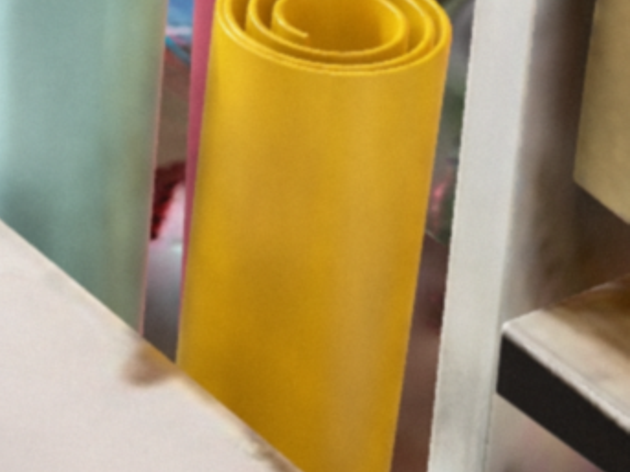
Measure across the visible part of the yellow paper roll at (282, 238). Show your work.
Physical span: about 6.3 cm
Endpoints: (191, 226), (420, 258)
Span in pixels = sqrt((420 - 191)^2 + (258 - 226)^2) = 231 px
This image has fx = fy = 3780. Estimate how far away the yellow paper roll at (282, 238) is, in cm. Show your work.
Depth = focal length * physical span / span in pixels = 3780 * 6.3 / 231 = 103.1 cm
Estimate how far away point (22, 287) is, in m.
1.015
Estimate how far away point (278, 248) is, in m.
1.008
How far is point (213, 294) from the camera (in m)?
1.027
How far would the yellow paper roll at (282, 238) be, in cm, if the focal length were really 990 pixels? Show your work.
Depth = focal length * physical span / span in pixels = 990 * 6.3 / 231 = 27.0 cm
